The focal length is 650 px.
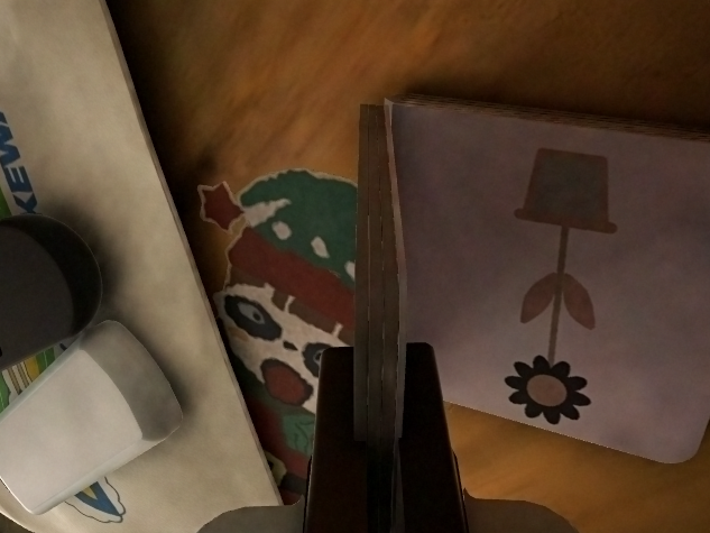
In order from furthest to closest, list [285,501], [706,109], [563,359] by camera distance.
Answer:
[285,501], [563,359], [706,109]

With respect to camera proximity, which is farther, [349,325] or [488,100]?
[349,325]

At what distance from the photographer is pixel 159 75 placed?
0.159 metres

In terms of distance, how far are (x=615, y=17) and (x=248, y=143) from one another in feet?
0.276

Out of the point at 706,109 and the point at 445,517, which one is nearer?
the point at 445,517

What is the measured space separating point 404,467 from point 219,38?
0.111 metres

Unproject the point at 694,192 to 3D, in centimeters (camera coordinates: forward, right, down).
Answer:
(11.3, 5.9, -1.3)

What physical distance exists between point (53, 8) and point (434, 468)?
5.30 inches

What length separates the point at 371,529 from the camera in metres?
0.085

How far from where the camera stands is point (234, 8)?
143 mm

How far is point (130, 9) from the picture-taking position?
154mm

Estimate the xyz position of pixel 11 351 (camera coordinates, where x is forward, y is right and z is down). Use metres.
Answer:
(0.202, -0.106, 0.026)

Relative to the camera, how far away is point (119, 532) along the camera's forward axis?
0.812 ft

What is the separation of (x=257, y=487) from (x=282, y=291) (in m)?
0.074

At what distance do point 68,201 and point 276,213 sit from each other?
0.065 m

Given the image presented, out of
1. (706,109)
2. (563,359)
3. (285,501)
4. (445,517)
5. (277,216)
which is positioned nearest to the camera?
(445,517)

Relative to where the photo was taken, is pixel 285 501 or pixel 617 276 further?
pixel 285 501

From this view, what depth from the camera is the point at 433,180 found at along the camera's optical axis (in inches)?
5.20

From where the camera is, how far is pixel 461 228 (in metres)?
0.134

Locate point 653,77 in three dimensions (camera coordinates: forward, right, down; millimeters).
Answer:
(115, 53, -33)

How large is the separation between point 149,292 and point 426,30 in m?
0.105

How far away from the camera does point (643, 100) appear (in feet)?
0.386

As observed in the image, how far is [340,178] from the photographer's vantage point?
0.496ft
